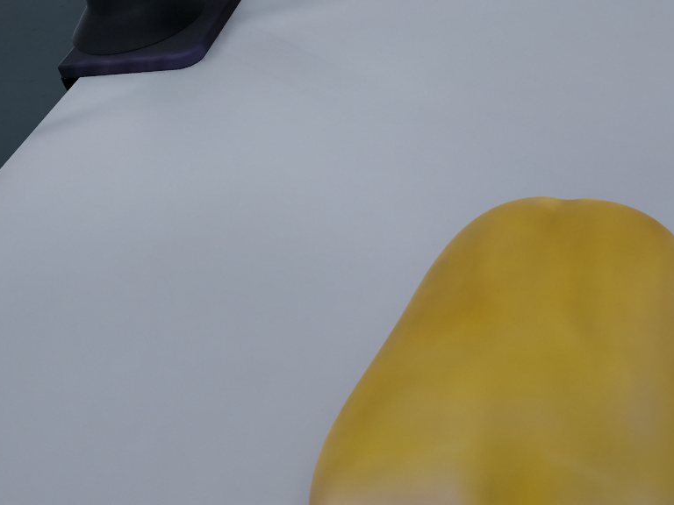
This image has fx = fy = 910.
**Question:** From this vantage point, how far off is point (362, 101) in centimetres? Tell me briefly.
**Answer:** The z-distance from the camera to point (362, 101) is 32.4 cm.

**Question:** What is the distance between the camera and point (534, 248) in centimetres? Tell me briefly.
**Answer:** Point (534, 248) is at a depth of 15.3 cm.

**Question:** Is point (656, 16) or is point (433, 214) the farther one from the camera? Tell me briefly.
**Answer:** Of the pair point (656, 16) and point (433, 214), the one farther out is point (656, 16).

**Question:** Can you estimate how far point (7, 367) is from point (516, 375) in centimetres? Tell me briefly.
**Answer:** distance from point (516, 375) to point (7, 367) is roughly 17.7 cm

